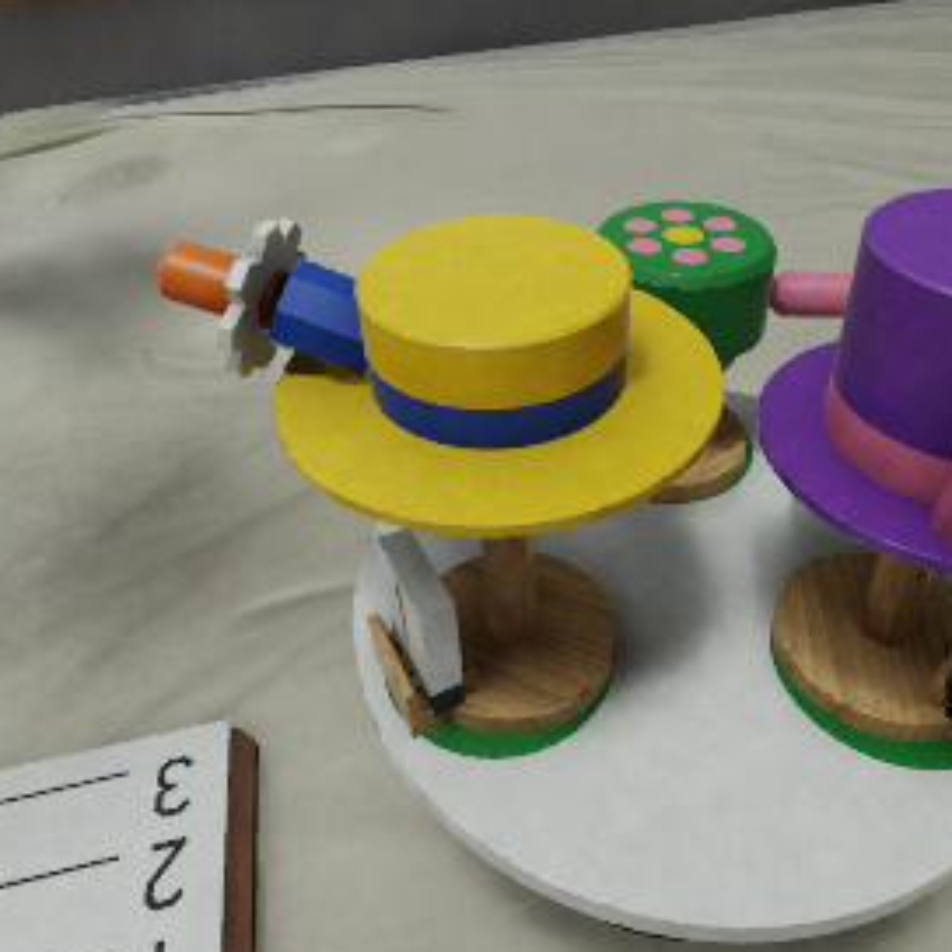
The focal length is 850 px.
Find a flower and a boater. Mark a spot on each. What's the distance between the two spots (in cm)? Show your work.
Flower: at (197, 285), depth: about 16.4 cm
Boater: at (376, 386), depth: about 15.8 cm
Offset across the image: about 4.0 cm
Depth offset = 16.4 - 15.8 = 0.6 cm
Total distance = sqrt(offset across the image^2 + depth offset^2) = sqrt(4.0^2 + 0.6^2) = 4.0 cm
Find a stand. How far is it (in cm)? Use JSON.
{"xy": [866, 610], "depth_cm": 20.7}
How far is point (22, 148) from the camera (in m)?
0.787
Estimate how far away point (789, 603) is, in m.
0.217
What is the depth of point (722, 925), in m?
0.163
